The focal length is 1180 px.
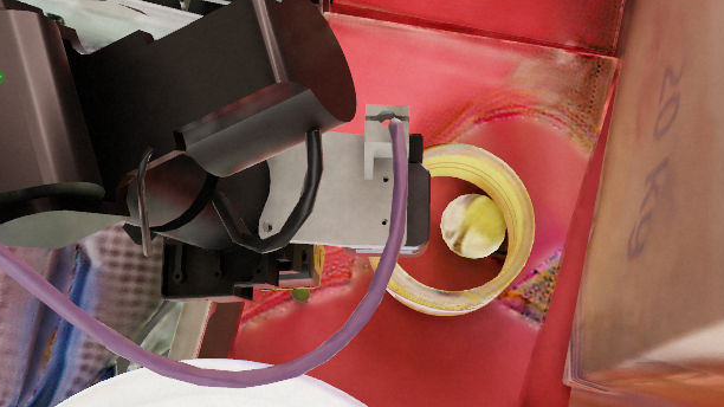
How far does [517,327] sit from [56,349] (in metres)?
0.28

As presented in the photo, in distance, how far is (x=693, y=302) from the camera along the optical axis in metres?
0.45

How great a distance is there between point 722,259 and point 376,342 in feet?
0.93

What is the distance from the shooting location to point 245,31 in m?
0.43

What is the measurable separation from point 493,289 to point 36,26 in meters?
0.31

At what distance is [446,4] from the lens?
28.63 inches

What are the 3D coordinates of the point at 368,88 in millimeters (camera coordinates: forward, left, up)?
(708, -4, 69)

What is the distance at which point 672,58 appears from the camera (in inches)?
22.92

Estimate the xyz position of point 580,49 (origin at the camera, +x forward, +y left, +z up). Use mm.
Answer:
(726, -134, 95)

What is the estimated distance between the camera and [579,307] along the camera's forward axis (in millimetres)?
677

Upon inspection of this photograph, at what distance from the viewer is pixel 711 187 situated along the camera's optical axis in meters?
0.46

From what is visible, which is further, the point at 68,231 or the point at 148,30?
the point at 148,30

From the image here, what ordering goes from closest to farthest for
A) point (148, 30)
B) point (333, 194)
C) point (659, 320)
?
point (659, 320) < point (333, 194) < point (148, 30)

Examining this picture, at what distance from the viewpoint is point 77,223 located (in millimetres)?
434

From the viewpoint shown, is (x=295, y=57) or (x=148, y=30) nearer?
(x=295, y=57)

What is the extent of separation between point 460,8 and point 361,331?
8.24 inches

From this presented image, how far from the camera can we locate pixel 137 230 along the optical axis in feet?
1.77
